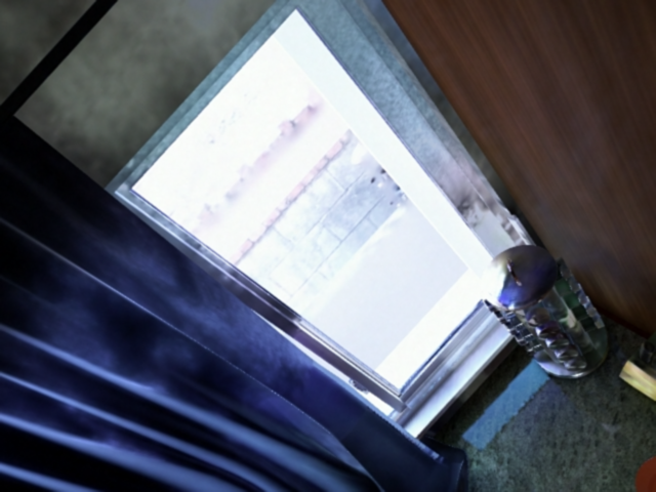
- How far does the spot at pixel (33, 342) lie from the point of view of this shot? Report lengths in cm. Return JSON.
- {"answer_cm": 80.2}
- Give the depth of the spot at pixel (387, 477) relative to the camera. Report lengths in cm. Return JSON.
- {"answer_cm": 118.0}
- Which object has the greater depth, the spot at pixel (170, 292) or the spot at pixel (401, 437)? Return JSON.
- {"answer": "spot at pixel (401, 437)"}
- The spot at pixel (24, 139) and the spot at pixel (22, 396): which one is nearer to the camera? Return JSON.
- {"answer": "spot at pixel (24, 139)"}
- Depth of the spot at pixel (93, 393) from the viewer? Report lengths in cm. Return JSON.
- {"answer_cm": 85.4}
